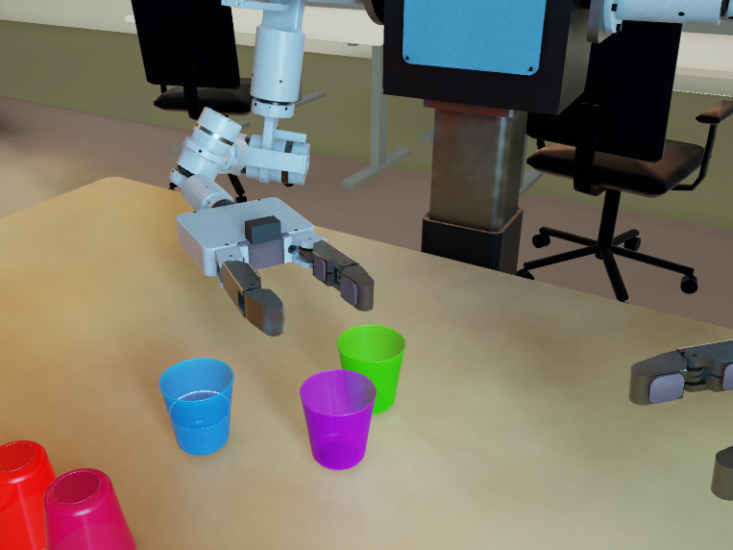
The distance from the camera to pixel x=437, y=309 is 107.1 cm.
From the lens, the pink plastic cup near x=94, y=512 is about 60.8 cm away.
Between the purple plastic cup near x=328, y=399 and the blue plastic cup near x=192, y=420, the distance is 14.6 cm.
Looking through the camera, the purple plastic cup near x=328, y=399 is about 79.5 cm away.
